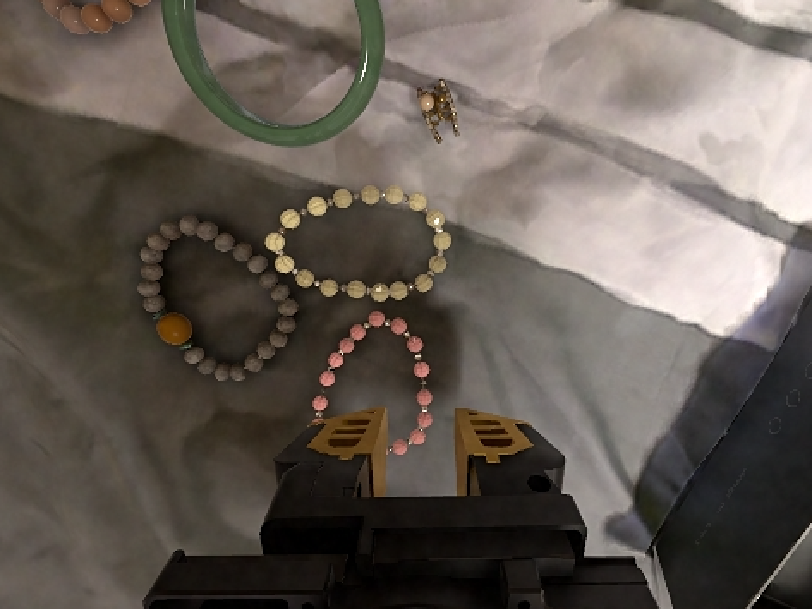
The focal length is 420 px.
Would a ruler show the yellow bead bracelet located at (282,266) as wider than 0.02 m? Yes.
Is it the pink bead bracelet located at (402,446) or the small hair clip that's closer to the camera? small hair clip
Report the longest visible dimension of the yellow bead bracelet located at (282,266). Use metres. Just the number. 0.076
